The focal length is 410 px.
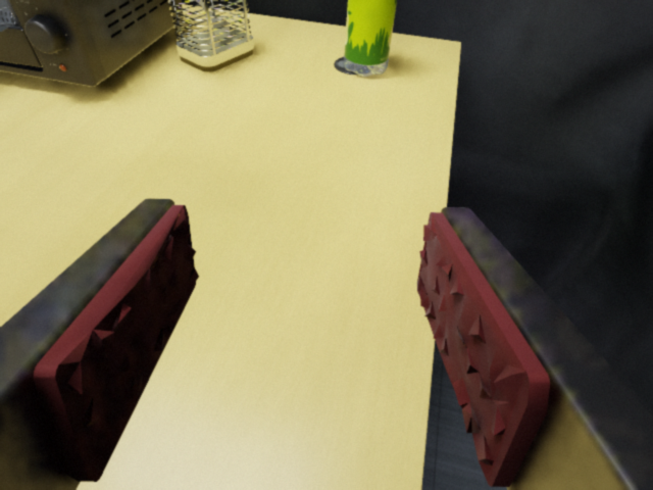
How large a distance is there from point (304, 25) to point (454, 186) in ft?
1.894

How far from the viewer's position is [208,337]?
0.987 feet

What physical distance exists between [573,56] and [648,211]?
349mm

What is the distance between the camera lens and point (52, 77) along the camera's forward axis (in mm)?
506

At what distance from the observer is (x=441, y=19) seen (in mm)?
806

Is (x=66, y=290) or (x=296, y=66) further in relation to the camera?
(x=296, y=66)

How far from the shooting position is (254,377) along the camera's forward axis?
0.282 meters

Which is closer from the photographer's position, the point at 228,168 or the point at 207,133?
the point at 228,168

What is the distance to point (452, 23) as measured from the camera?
0.805 metres

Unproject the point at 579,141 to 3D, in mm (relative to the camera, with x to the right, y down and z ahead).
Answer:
(544, -223, 874)

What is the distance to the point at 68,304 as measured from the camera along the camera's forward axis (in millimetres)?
44

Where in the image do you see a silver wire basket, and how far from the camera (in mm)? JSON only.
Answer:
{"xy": [203, 57], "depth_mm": 561}

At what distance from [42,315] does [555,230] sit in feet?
4.101

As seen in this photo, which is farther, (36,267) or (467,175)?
(467,175)

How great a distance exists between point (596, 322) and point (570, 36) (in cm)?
68.7

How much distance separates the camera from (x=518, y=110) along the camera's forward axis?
86.1cm

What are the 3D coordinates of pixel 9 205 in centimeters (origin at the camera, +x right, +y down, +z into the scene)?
(-30.2, -3.7, 38.6)

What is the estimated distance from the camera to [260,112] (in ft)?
1.678
